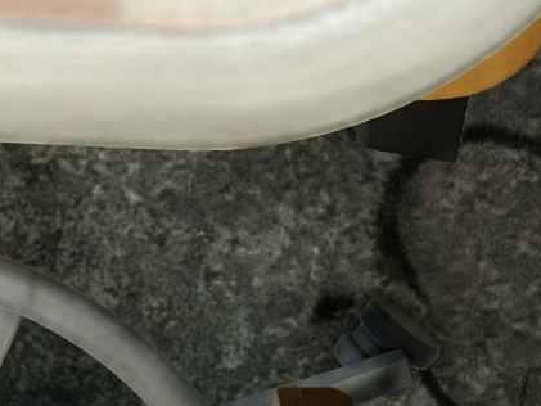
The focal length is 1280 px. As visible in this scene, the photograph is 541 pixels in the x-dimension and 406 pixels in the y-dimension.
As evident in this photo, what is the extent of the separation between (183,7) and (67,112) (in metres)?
0.014

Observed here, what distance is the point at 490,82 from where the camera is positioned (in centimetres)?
24.4

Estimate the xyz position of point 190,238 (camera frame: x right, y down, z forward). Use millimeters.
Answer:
(-60, 27, 959)

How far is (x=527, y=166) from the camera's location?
971 mm

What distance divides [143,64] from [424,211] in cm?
90.9

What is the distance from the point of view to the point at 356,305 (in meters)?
0.988

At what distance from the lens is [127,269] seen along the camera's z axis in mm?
961

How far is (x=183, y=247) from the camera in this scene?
37.81 inches

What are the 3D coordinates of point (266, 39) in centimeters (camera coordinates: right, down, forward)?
(0.0, -0.9, 7.3)

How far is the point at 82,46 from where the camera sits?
0.236 feet

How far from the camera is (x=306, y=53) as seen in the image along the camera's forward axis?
0.073m

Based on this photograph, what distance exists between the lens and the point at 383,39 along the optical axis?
0.242 ft

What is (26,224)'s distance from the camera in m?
0.942

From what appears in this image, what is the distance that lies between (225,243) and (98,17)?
0.888 meters

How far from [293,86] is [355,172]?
88.7 cm

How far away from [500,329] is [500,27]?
3.125 ft

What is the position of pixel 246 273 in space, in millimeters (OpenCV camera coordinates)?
(-19, 53, 971)
